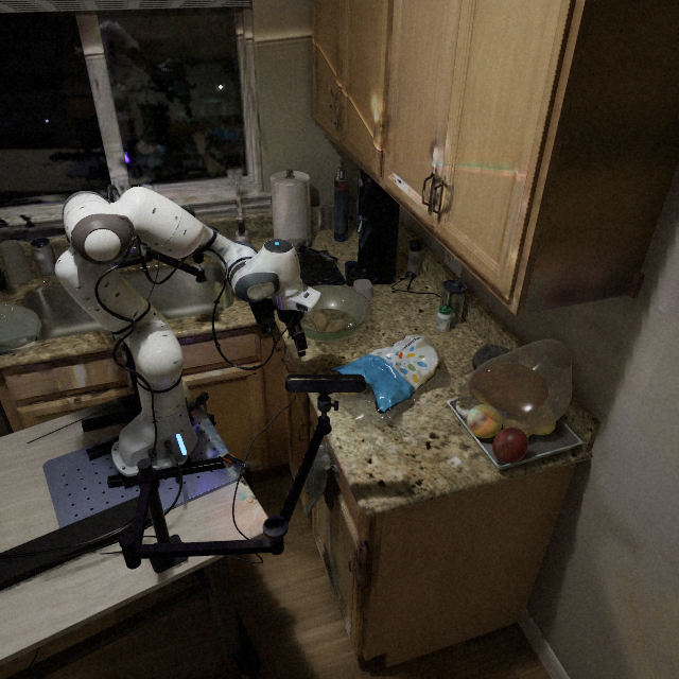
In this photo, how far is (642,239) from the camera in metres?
1.289

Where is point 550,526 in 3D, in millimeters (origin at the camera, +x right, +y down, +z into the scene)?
(652, 580, 1851)

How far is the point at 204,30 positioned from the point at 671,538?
2204 millimetres

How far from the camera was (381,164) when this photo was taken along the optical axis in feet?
6.084

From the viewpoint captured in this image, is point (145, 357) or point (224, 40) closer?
point (145, 357)

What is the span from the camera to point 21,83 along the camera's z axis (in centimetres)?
209.8

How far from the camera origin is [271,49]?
7.362 ft

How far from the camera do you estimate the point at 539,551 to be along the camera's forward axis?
1.919 metres

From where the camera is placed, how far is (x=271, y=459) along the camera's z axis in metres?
2.605

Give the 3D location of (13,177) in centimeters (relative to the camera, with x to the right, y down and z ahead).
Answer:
(-123.1, -61.0, 225.7)

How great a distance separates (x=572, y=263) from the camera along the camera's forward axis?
126.2cm

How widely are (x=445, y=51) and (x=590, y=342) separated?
799 mm

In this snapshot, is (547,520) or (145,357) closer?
(145,357)

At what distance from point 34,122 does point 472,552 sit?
2.111 meters

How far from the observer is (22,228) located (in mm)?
2304

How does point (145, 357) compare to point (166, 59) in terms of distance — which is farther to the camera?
point (166, 59)

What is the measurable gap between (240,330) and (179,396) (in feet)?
2.166
